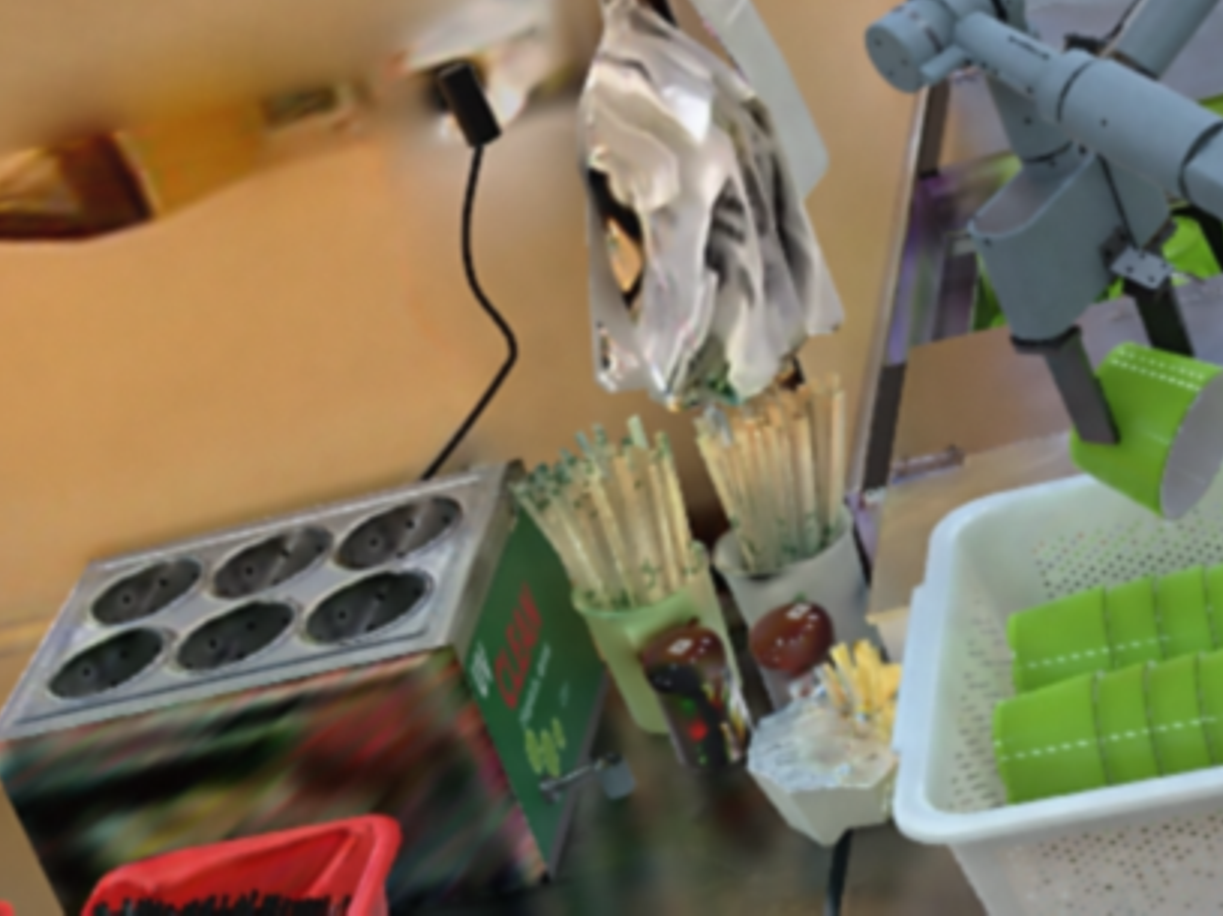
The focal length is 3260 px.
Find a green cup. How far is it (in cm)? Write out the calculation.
Location: (1164, 388)
Opposite edges: (1127, 498), (1183, 357)
Span in pixels = sqrt((1183 - 1127)**2 + (498 - 357)**2) = 152 px
True span ~ 10.0 cm
Distance = focal length * true span / span in pixels = 3260 * 10.0 / 152 = 214.5 cm
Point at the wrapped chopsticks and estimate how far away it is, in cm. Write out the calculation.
Location: (608, 521)
Opposite edges: (562, 556), (675, 478)
Span in pixels = sqrt((675 - 562)**2 + (556 - 478)**2) = 137 px
True span ~ 10.7 cm
Distance = focal length * true span / span in pixels = 3260 * 10.7 / 137 = 254.6 cm
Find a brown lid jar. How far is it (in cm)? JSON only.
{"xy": [710, 725], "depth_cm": 246.8}
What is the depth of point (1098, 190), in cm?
210.2
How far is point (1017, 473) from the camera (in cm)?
251.0
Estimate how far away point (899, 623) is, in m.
2.404
